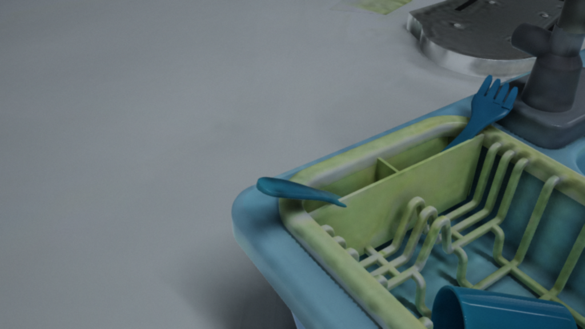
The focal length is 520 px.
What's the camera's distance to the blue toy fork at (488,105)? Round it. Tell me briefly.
0.29m.
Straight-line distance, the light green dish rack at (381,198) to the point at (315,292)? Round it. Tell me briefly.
Straight line: 0.07m.
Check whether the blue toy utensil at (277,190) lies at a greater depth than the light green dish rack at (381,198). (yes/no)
no
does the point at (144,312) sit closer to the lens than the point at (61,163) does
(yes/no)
yes
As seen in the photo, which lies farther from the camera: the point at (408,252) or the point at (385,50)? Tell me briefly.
The point at (385,50) is further away.
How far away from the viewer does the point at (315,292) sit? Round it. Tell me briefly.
Depth: 0.21m.
